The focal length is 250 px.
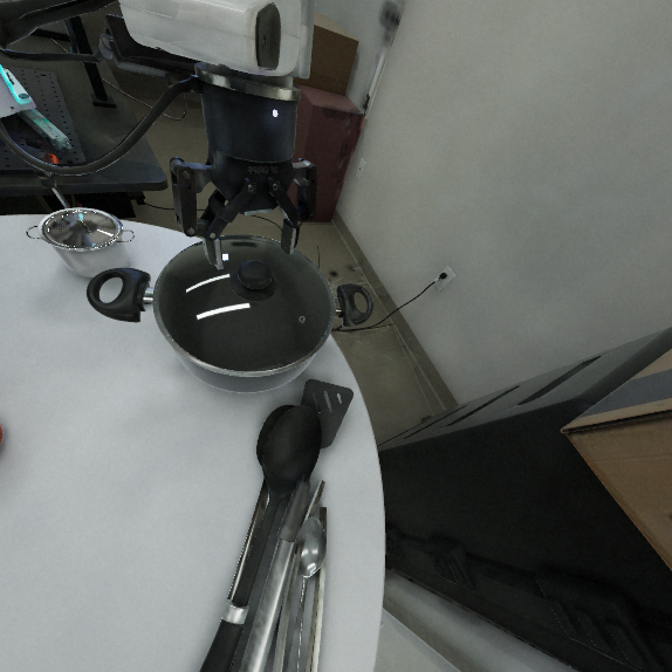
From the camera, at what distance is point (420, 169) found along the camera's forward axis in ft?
3.907

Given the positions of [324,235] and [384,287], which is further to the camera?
[324,235]

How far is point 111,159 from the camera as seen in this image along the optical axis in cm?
16.3

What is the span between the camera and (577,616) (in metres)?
0.371

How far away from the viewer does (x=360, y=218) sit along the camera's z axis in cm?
166.2

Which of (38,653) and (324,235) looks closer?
(38,653)

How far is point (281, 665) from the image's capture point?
25.2cm

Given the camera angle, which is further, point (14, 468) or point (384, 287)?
point (384, 287)

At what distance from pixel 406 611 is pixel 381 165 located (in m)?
1.852

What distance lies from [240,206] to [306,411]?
270mm

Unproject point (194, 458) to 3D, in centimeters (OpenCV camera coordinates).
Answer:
(-18.8, 16.0, 32.5)

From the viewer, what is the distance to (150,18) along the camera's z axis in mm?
107

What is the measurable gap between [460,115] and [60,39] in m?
1.407

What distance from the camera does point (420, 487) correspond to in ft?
2.174

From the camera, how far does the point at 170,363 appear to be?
1.222ft

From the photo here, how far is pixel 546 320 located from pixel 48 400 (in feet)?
4.148

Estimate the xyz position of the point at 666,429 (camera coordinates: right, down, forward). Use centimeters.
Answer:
(26.9, 7.5, 21.8)
